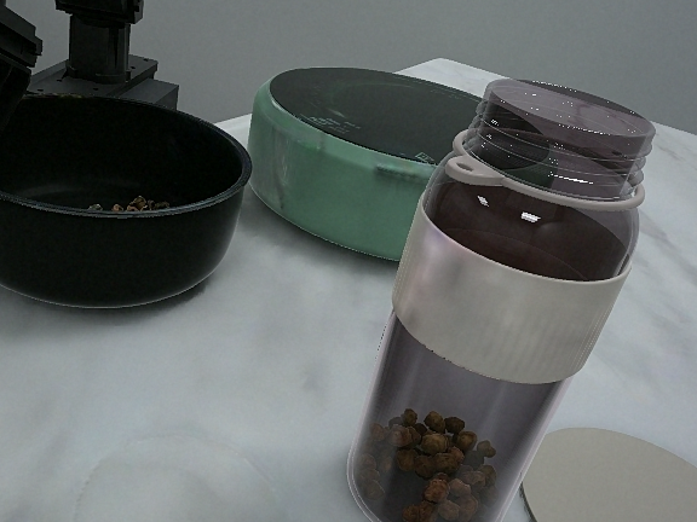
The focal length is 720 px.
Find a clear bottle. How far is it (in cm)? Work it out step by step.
Pixel: (471, 430)
Edges: (394, 281), (596, 342)
Span in pixels = sqrt((596 - 394)^2 + (342 - 281)^2) = 211 px
True span: about 7.8 cm
Depth = focal length * true span / span in pixels = 720 * 7.8 / 211 = 26.6 cm
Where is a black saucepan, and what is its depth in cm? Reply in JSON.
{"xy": [103, 139], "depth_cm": 54.8}
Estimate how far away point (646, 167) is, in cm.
88.0
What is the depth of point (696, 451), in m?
0.415
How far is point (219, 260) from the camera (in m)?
0.462
